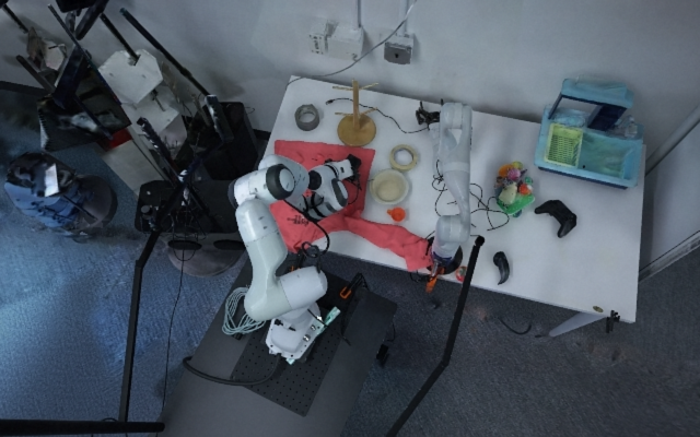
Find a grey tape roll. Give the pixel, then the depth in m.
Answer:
(307, 108), 2.327 m

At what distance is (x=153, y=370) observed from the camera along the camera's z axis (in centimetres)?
270.4

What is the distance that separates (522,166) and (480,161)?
170 millimetres

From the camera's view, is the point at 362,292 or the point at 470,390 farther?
the point at 470,390

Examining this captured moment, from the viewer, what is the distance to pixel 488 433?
2.557 metres

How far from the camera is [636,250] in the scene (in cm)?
209.8

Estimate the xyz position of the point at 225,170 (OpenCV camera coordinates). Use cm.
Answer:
(-66.7, -25.5, 290.4)

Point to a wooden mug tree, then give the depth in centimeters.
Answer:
[360, 133], 230.3 centimeters

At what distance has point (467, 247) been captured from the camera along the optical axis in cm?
212.2

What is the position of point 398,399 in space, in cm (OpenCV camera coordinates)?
(23.6, 87.8, 262.3)

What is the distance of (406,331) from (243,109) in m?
1.398

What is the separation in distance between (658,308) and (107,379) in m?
2.797

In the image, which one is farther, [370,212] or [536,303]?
[536,303]

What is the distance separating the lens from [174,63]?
2239 mm

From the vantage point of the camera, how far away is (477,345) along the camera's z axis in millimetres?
2703

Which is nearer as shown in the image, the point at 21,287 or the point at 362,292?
the point at 362,292

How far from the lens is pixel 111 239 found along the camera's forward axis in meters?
2.963

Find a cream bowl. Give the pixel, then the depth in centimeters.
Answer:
(392, 186), 222.4 centimeters

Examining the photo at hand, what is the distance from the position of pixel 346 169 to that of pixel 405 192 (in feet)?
0.977

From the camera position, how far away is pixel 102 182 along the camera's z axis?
299.4 cm

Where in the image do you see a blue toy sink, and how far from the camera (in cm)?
(619, 153), 223.3 cm

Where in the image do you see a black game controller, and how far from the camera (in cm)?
(551, 204), 211.8 cm

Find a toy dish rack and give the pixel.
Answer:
[558,130]
